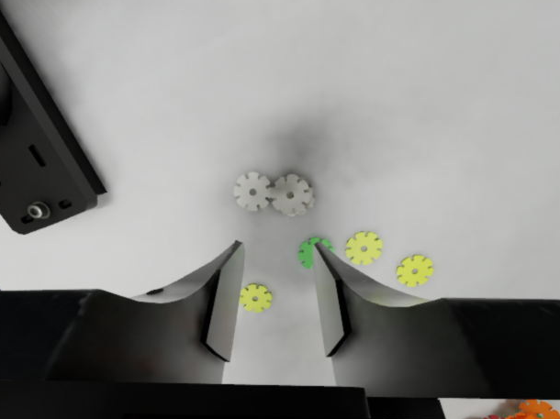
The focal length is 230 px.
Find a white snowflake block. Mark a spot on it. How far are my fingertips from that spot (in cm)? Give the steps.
Where the fingertips would meet: at (277, 240), depth ≈ 14.3 cm
White snowflake block: at (262, 189), depth ≈ 18.5 cm
Ahead = object depth − fingertip depth = 18.5 − 14.3 = 4.2 cm
Right of the fingertips ≈ -1.1 cm
Down from the fingertips ≈ -4.0 cm
Total distance = √(ahead² + right² + down²) = √(4.2² + (-1.1)² + (-4.0)²) = 5.9 cm
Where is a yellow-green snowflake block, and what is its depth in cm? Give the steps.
Position in the image: (408, 267)
Edges: (396, 273), (433, 267)
Apparent size = √((433 − 396)² + (273 − 267)²) = 37 px
Real size ≈ 3.2 cm
Depth = focal length × real size / apparent size = 230 × 3.2 / 37 = 19.9 cm
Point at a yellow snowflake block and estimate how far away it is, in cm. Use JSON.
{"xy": [359, 236], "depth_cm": 19.6}
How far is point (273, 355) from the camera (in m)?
0.24
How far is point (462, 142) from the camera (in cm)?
17.2
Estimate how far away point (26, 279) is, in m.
0.22
